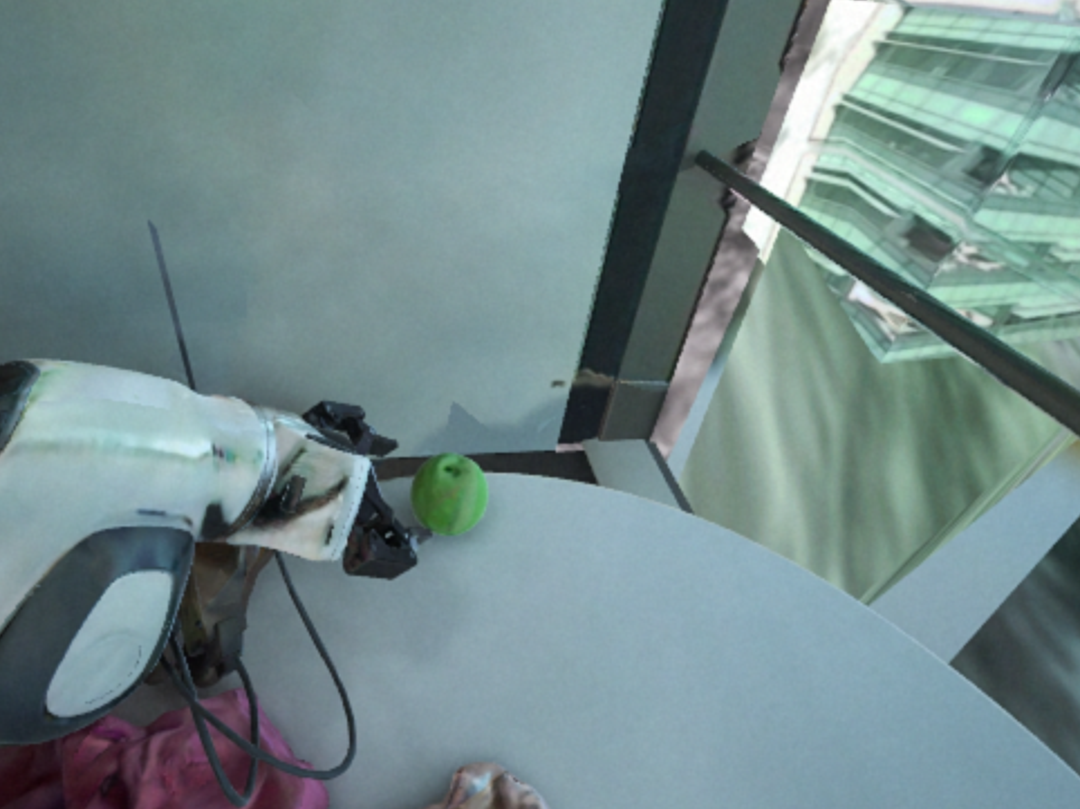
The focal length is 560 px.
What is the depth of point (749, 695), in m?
0.48
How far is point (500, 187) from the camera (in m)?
1.23
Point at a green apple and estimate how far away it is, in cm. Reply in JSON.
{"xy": [444, 494], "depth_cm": 54.6}
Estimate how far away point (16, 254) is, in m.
1.14
